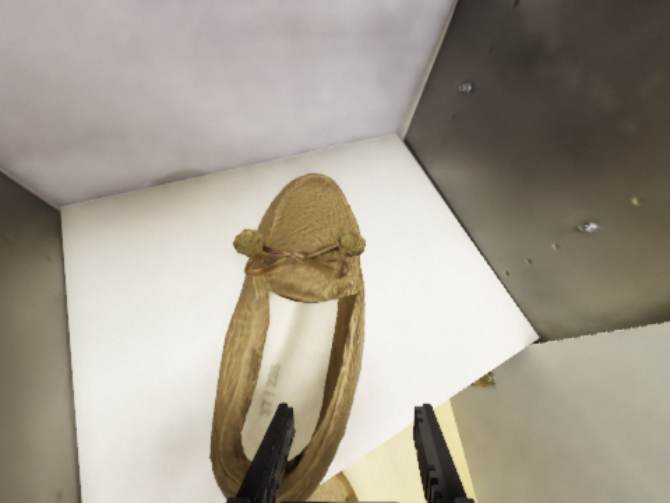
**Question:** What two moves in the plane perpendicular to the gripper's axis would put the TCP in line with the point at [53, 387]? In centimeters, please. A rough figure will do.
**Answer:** Go 20 cm left and 3 cm down.

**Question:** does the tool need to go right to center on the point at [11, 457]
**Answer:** nope

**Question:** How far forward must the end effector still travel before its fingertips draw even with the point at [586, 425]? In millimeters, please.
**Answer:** About 77 mm, forward only.

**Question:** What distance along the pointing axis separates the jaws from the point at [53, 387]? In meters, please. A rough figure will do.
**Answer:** 0.05 m along the approach axis.

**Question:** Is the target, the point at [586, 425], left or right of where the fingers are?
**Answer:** Right for the point at [586, 425].

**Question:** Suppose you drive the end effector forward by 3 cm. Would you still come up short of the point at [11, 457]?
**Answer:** nope

